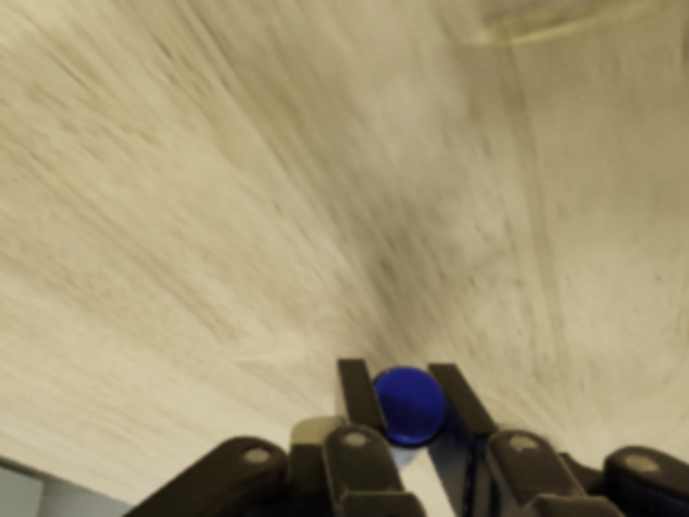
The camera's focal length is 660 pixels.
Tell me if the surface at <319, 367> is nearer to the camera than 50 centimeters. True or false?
True.
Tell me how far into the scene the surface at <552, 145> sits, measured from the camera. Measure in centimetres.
14
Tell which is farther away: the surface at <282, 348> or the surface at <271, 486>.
surface at <282, 348>
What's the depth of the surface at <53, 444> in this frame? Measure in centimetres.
33
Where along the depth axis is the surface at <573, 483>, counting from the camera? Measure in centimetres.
11
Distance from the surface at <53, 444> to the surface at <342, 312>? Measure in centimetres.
21
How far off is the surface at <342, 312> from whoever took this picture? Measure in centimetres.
20
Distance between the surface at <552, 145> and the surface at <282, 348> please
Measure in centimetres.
12
